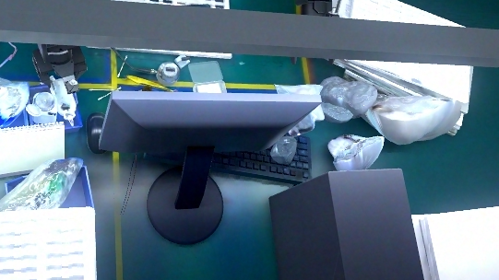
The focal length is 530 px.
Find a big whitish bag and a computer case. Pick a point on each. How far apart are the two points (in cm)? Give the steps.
Big whitish bag: pixel (430, 113), depth ≈ 139.9 cm
Computer case: pixel (363, 242), depth ≈ 109.5 cm
Gap across the image ≈ 37.9 cm
Depth gap = 139.9 - 109.5 = 30.4 cm
Straight-line distance = sqrt(gap across the image^2 + depth gap^2) = sqrt(37.9^2 + 30.4^2) = 48.6 cm
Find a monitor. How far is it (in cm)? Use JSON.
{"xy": [208, 119], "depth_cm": 108.4}
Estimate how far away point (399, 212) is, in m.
1.14
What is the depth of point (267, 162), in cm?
141.4
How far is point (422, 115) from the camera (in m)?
1.39
